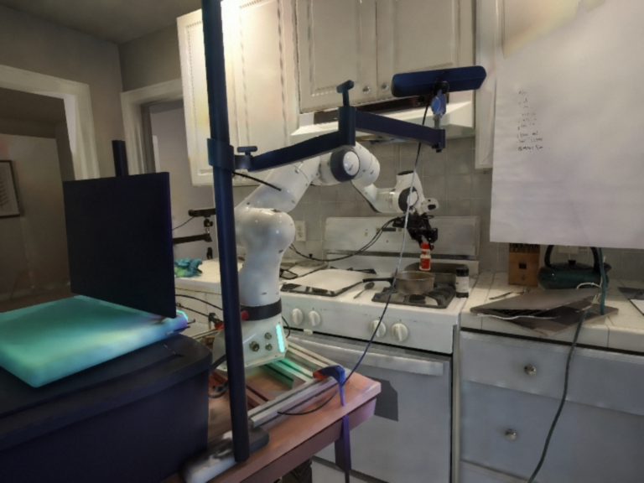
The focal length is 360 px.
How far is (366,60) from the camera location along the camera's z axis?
1508 millimetres

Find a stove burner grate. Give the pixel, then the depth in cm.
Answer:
(448,297), 129.1 cm

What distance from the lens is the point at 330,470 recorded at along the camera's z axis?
4.641 feet

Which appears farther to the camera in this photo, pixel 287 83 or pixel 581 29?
pixel 287 83

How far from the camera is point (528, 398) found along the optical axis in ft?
3.604

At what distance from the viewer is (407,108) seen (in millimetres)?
1432

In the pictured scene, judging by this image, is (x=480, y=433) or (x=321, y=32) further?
(x=321, y=32)

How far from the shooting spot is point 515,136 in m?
1.265

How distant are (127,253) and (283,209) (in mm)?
408

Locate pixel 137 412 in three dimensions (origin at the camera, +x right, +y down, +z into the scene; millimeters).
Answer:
(-281, 261, 556)

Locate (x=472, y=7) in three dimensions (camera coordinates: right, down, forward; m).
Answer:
(0.537, -0.833, 1.297)

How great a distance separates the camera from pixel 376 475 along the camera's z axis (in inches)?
51.58

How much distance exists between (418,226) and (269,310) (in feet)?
2.347

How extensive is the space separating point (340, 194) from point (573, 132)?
3.534ft

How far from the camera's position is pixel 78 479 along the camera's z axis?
1.671 feet

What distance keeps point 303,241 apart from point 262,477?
154.1cm

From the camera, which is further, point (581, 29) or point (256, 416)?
point (581, 29)

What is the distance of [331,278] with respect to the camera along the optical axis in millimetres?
1569
